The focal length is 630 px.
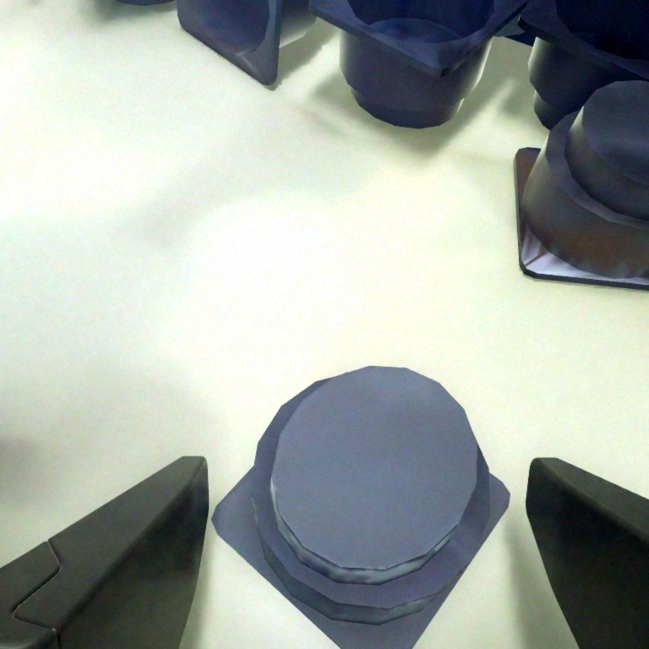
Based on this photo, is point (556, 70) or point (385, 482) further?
point (556, 70)

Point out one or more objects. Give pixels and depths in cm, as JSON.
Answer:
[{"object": "small grey container", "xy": [362, 514], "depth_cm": 9.4}]

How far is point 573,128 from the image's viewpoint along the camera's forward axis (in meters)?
0.146

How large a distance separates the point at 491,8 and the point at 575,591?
5.60 inches

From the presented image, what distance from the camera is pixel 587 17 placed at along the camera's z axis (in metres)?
0.182

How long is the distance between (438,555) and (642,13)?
16.2 centimetres

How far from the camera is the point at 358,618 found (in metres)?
0.106

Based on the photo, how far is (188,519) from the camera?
0.295ft

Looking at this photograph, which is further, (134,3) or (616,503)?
(134,3)

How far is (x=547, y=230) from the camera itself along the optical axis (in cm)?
15.2

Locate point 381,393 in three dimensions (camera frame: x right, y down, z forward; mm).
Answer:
(9, 11, 104)

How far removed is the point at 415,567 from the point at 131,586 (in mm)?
44

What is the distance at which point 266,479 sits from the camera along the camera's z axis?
10.6cm

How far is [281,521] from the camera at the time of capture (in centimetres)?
9.5

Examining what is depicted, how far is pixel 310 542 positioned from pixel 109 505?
0.029 m

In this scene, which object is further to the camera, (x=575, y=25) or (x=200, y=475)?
(x=575, y=25)

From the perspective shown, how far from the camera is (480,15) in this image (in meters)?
0.173

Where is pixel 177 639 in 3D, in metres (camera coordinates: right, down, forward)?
(-0.020, 0.044, 0.088)
